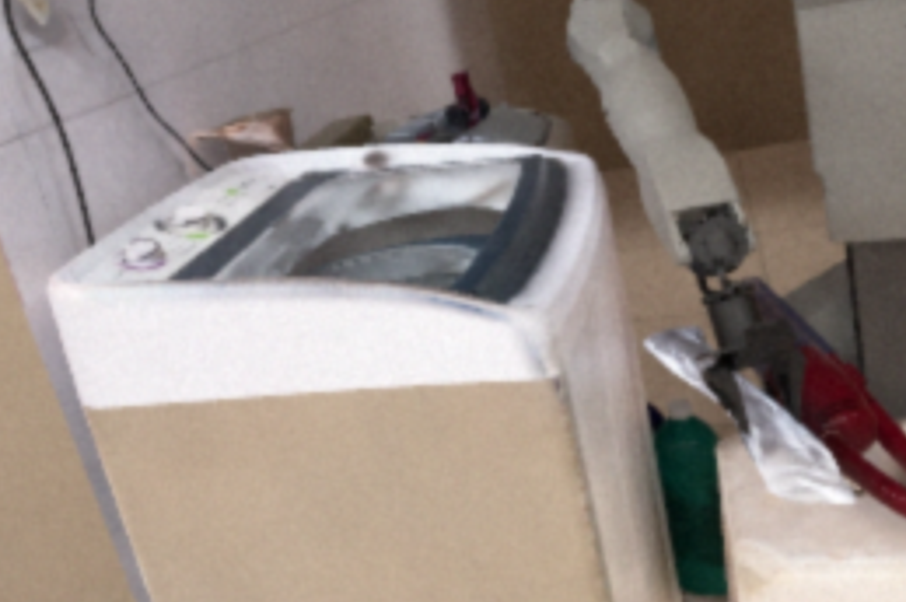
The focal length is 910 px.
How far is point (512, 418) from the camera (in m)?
0.929
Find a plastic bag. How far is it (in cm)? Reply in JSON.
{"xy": [820, 481], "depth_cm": 90.2}
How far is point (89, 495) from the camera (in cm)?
131.2
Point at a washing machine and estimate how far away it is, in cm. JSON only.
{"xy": [393, 498], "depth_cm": 101.8}
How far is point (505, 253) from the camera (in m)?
1.052
